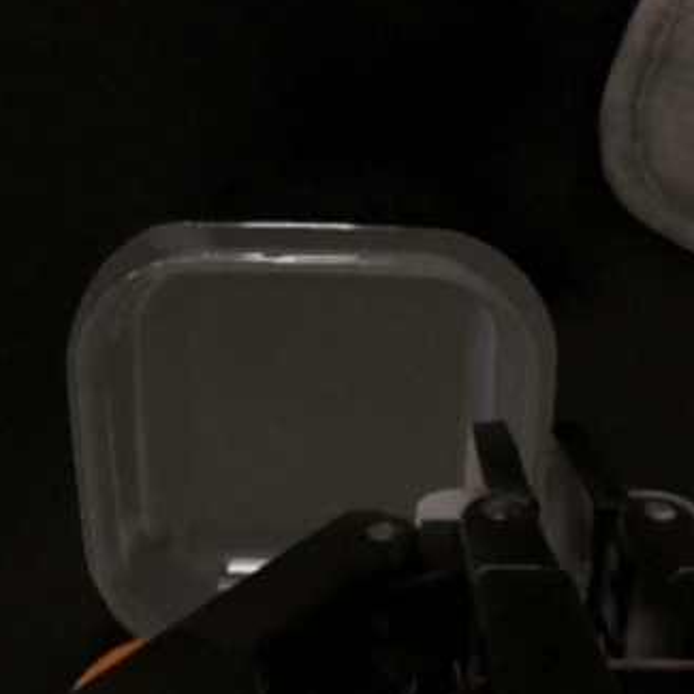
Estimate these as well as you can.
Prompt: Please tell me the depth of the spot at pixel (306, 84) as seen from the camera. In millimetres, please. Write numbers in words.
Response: two hundred fourteen millimetres

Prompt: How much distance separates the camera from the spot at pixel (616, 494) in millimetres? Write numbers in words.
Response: one hundred thirty-four millimetres

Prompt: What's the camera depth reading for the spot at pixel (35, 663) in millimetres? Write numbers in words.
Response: two hundred sixty-seven millimetres

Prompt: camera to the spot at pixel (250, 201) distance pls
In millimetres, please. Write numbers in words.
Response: two hundred twenty-three millimetres

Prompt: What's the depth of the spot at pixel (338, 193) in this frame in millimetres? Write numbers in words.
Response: two hundred twenty-one millimetres

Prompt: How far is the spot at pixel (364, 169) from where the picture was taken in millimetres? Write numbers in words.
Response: two hundred nineteen millimetres

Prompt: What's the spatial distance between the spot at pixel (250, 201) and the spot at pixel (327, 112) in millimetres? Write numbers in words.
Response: thirty-one millimetres

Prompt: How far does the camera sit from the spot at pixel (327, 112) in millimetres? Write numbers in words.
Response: two hundred sixteen millimetres

